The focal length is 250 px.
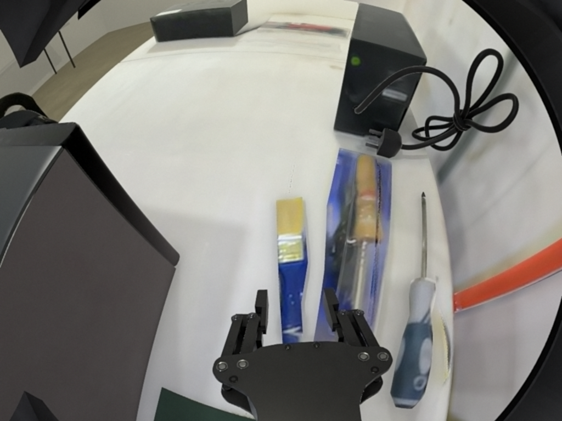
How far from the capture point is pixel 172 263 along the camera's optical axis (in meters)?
0.230

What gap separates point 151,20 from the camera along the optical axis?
517mm

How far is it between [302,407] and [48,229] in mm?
143

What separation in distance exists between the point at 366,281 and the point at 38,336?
0.245 metres

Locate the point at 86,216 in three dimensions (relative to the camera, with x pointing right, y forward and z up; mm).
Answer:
(-110, 112, -3)

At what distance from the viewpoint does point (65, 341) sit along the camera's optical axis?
0.091 m

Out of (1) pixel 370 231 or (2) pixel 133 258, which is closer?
(2) pixel 133 258

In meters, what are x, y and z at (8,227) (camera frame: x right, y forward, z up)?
(-0.119, 0.062, -0.007)

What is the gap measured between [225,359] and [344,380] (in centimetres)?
5.9

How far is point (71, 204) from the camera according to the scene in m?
0.099

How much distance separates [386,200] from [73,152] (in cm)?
29.4

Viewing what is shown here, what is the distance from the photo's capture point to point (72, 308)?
10.0 centimetres

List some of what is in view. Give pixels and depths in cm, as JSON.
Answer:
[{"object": "black power cord", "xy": [382, 86], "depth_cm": 23.9}, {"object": "blue grey screwdriver", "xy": [422, 303], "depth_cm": 19.3}, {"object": "blue paint brush", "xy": [292, 326], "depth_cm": 20.2}]

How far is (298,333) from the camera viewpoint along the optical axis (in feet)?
0.651

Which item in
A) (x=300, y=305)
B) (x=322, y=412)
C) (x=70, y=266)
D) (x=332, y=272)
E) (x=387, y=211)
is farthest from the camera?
(x=387, y=211)

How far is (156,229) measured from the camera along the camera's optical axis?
0.194 meters

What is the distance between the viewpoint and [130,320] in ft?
0.524

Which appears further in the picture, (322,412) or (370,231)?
(370,231)
